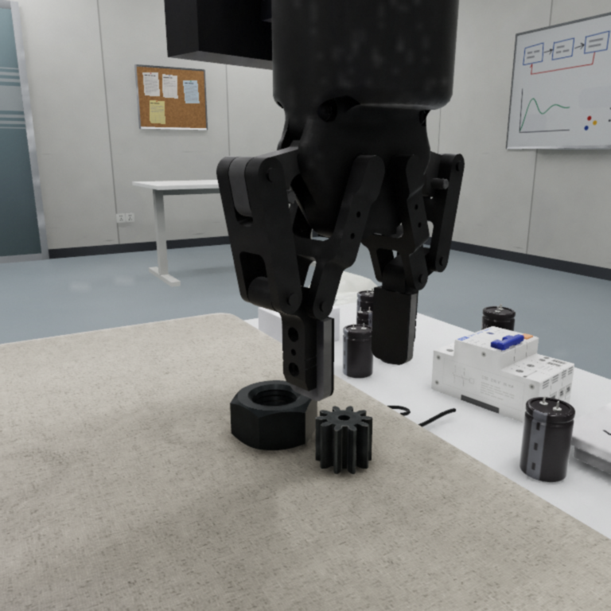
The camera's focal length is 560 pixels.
Q: How far is the small gear located at (x=344, y=435) from me, looking through this camera in centimetres?
A: That's 28.9cm.
Q: In terms of distance to the camera, which is greater: the black nut located at (x=263, y=418) or the black cylinder located at (x=545, y=446)?
A: The black cylinder sits farther back.
Q: From this vantage point, how far off is the white circuit breaker located at (x=464, y=375) in centimetres?
A: Roughly 48.2cm.
Q: What's nearer the camera in this picture, point (x=13, y=407) or point (x=314, y=554)?
A: Point (x=314, y=554) is closer.
Q: Which is closer to where the photo was taken from, point (x=432, y=593) or point (x=286, y=457)?
A: Point (x=432, y=593), it seems.
Q: Find the distance between point (x=493, y=563) and the camera. (Unit: centimetres)
A: Its depth is about 22.7cm.
